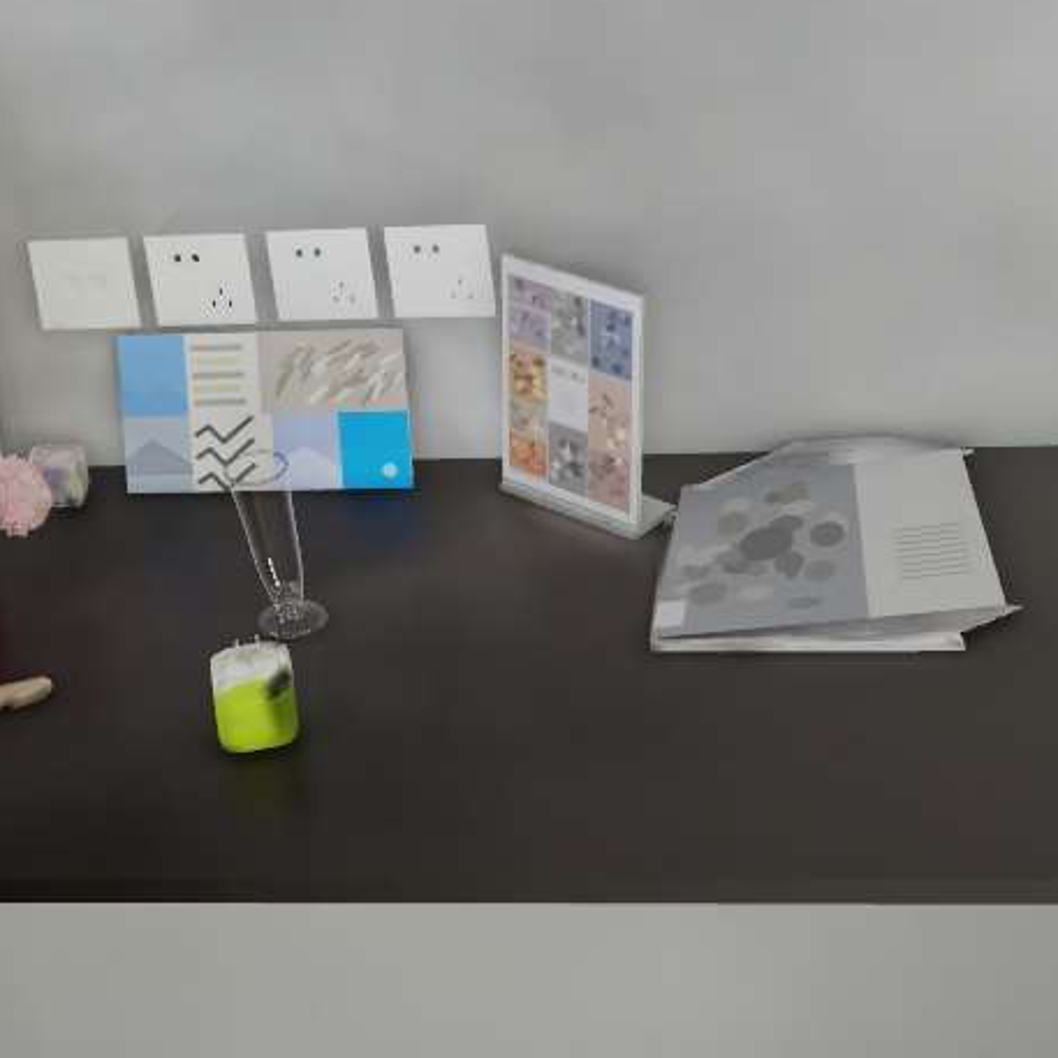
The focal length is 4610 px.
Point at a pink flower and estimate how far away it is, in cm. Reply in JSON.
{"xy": [21, 515], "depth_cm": 378.2}
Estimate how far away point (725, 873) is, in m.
3.384
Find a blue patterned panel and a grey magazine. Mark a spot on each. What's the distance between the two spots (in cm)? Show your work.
Blue patterned panel: pixel (172, 403), depth ≈ 393.1 cm
Grey magazine: pixel (910, 559), depth ≈ 368.9 cm
Difference in the image plane ≈ 61.8 cm
Depth difference = 393.1 - 368.9 = 24.2 cm
Straight-line distance = √(difference in the image plane² + depth difference²) = √(61.8² + 24.2²) = 66.4 cm
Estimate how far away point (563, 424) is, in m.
3.821
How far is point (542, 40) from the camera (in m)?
3.740
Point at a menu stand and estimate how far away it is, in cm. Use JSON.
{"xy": [582, 329], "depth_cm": 377.2}
